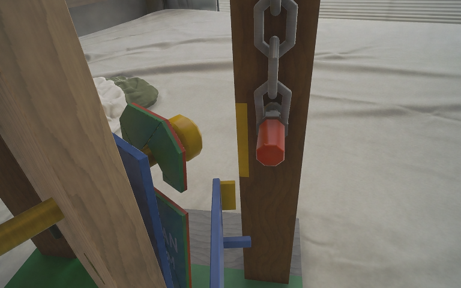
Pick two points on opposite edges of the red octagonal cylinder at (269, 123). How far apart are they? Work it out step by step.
Actual span ~ 1.4 cm
Endpoints: (256, 123), (287, 123)
Apparent span = 287 - 256 = 31 px
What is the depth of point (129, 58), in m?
0.78
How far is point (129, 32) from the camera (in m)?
1.03
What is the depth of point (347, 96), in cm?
49.6
